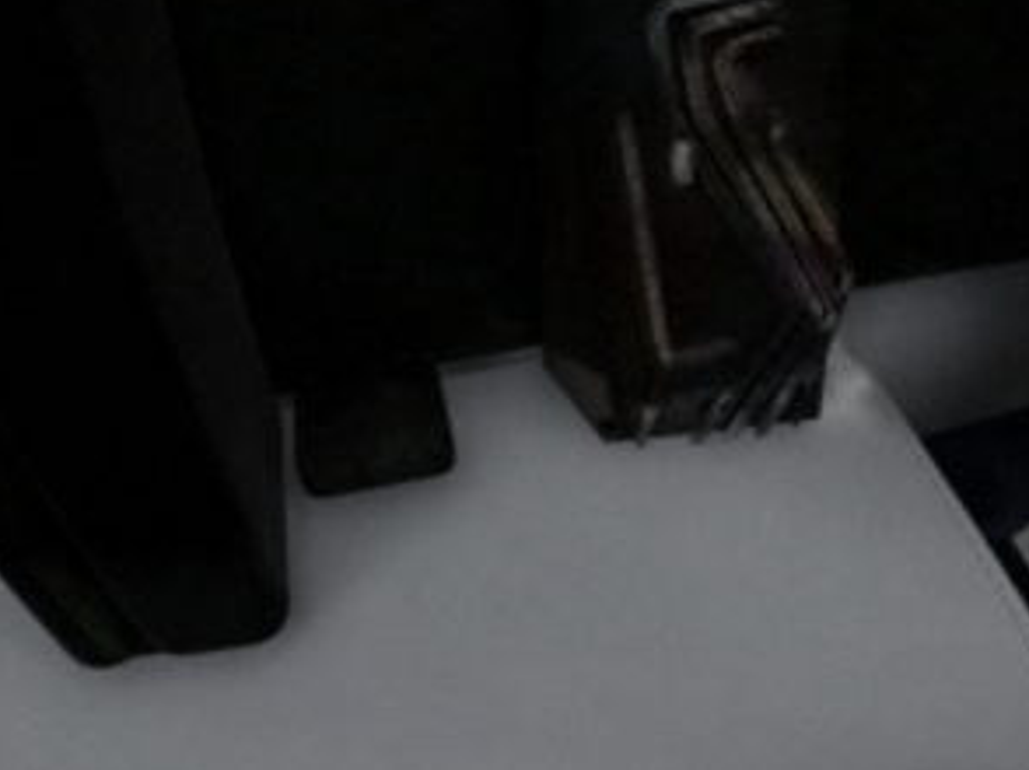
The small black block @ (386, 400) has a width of sixty-three millimetres.
